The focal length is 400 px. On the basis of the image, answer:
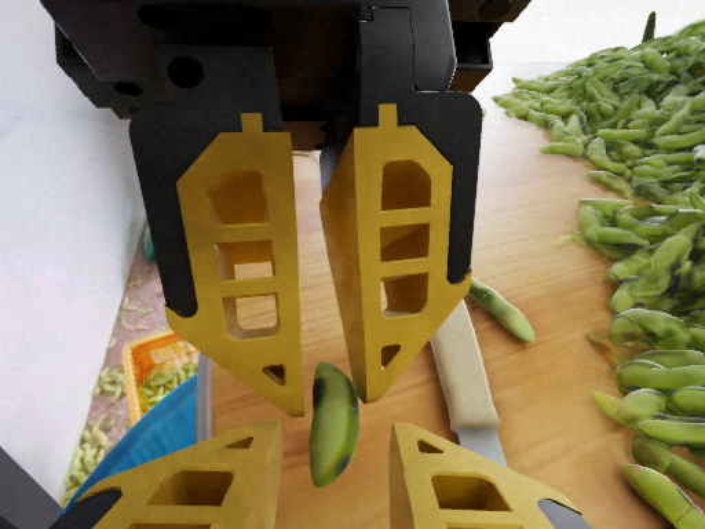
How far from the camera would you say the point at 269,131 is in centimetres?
7.1

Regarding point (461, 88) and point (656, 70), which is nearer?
point (461, 88)

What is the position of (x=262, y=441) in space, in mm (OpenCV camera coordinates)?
(-17, 34, 77)

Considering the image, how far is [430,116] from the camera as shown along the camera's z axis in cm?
7.7

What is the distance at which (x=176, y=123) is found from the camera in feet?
0.222

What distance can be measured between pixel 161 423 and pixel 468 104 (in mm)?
316

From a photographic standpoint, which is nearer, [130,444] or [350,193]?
[350,193]

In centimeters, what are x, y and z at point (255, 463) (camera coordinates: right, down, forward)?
(-1.7, 3.4, 6.9)

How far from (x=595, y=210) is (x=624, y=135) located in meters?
0.145

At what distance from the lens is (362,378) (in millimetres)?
93

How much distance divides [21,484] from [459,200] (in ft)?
1.586

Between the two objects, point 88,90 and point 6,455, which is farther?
point 6,455

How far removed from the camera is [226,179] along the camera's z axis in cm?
7.5

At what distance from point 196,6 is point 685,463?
0.215 m

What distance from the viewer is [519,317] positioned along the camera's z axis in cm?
20.9

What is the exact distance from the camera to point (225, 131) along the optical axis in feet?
0.227

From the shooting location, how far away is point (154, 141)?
6.7cm
